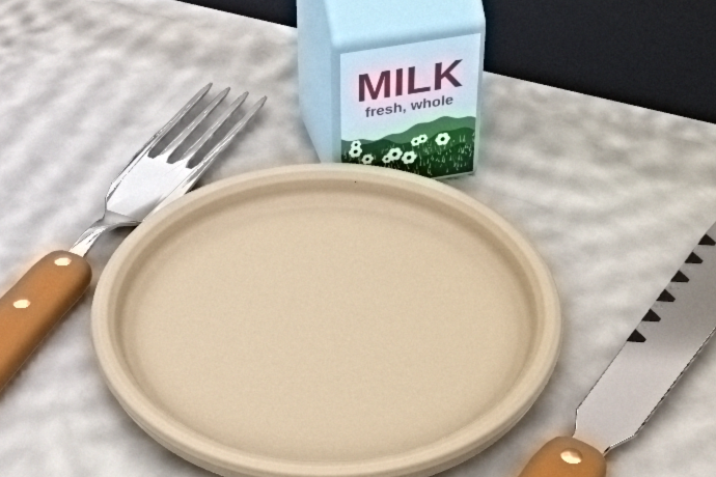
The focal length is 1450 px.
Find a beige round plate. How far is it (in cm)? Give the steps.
Position in the image: (320, 383)
Opposite edges: (90, 328), (563, 328)
Span in pixels = 563 - 90 = 473 px
Physical span: about 12.3 cm
Distance from the camera = focal length * physical span / span in pixels = 1450 * 12.3 / 473 = 37.7 cm
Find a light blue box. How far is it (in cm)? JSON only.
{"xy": [380, 8], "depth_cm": 41.7}
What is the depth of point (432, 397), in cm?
36.6
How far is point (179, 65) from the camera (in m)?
0.514
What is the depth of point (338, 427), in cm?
35.9
